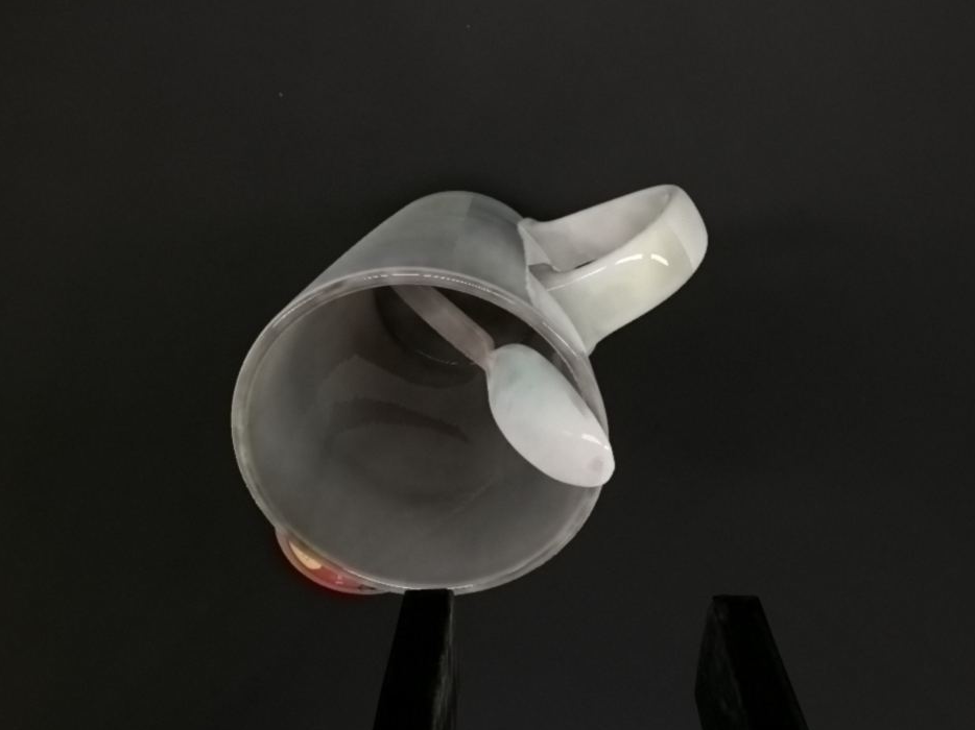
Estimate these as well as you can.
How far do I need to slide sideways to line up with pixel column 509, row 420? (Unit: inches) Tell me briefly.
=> From here, 0.5 inches to the left.
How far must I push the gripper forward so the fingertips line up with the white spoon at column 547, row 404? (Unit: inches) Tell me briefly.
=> Roughly 2.5 inches ahead of the tips.
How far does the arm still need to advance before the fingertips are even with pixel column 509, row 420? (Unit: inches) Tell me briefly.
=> Roughly 2.8 inches.
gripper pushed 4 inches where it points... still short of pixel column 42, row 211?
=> Yes.
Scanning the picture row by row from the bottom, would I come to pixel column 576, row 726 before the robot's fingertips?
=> Yes.
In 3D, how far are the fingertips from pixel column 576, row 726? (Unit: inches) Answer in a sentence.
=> Pixel column 576, row 726 is 12.3 inches away.
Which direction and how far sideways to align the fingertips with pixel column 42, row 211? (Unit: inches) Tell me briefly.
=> 7.1 inches to the left or so.
